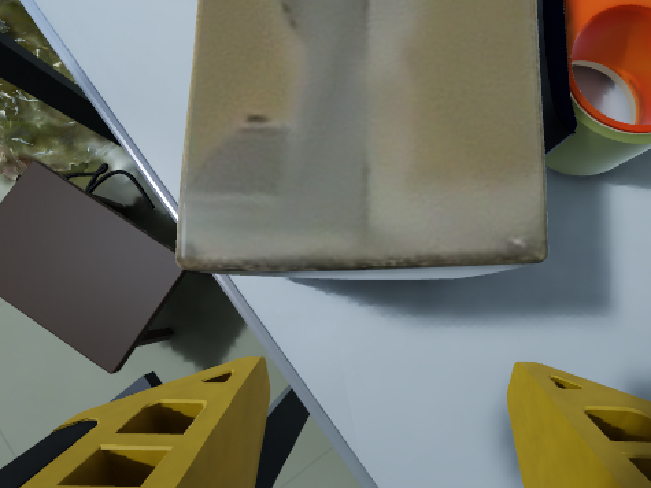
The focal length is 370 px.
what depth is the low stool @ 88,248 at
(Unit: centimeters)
81.3cm
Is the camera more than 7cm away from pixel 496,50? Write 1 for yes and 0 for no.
1
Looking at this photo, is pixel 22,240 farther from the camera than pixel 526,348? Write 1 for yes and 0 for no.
1
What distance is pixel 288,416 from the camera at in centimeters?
44.9cm
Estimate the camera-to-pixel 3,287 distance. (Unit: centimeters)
82.5cm
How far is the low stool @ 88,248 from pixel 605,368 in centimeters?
88.0cm
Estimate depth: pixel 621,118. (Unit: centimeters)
24.3cm
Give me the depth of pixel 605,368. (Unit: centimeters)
22.4cm
